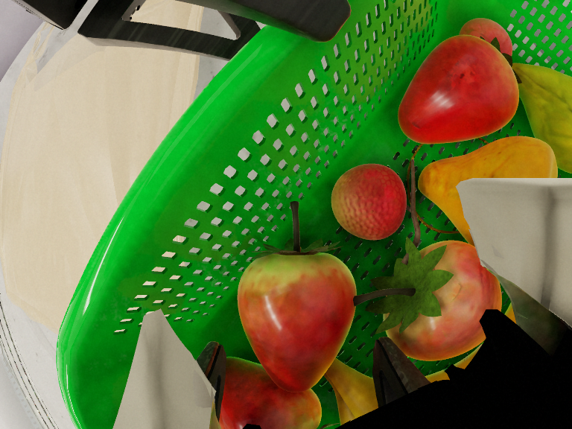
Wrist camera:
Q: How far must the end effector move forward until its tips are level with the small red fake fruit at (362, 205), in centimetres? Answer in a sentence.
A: Projected onto the approach axis, the distance from the fingertips to the small red fake fruit at (362, 205) comes to 4.1 cm.
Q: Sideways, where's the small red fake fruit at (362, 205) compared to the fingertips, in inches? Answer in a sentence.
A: Taken left-right from the claw, the small red fake fruit at (362, 205) is located 1.1 in to the right.
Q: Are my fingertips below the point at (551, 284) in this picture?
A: Yes.
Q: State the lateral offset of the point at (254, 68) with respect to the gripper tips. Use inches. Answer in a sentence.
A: Centering the tool tip on the point at (254, 68) calls for a sideways translation of 0.6 in to the left.
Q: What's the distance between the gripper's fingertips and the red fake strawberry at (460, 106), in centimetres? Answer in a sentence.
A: The red fake strawberry at (460, 106) lies roughly 13.7 cm from the fingertips.
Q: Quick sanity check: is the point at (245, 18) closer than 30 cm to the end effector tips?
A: yes
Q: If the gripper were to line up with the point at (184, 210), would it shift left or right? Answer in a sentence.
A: Compared with the jaws, the point at (184, 210) is off to the left.
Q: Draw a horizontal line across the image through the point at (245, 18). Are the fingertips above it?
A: No.
